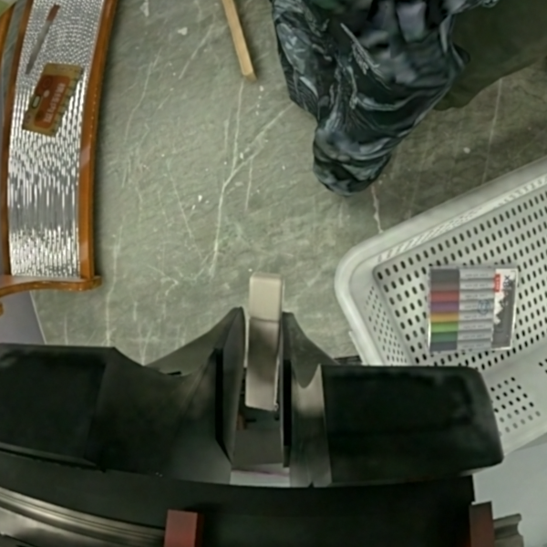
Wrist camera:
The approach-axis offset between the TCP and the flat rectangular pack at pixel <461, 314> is 125 millimeters.
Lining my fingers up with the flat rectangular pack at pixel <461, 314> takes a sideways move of 209 millimeters to the right.
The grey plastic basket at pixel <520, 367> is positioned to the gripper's right.
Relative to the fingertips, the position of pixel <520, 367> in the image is lower.
